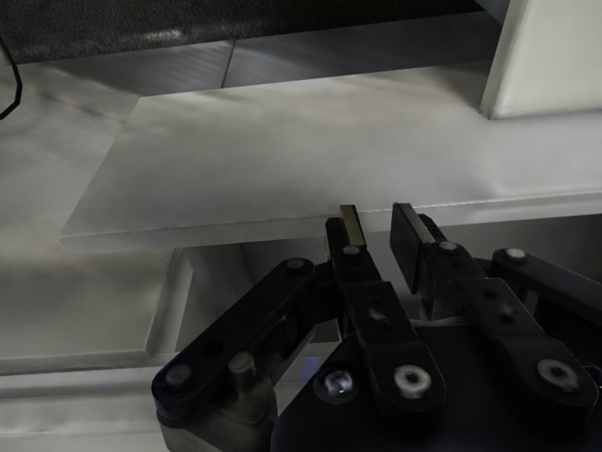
**How far to the left or right of where the gripper is pointing is the spot at pixel 253,262?**
Left 8.4 cm

**Along the direction of approach, how far does the spot at pixel 169,236 lie ahead of the tips?**
5.1 cm

**How far does the TCP still need to travel forward to reach the level of the spot at pixel 184,122?**
16.3 cm

**How far is the spot at pixel 184,122 laterally from where the fingertips are?**
Left 12.3 cm

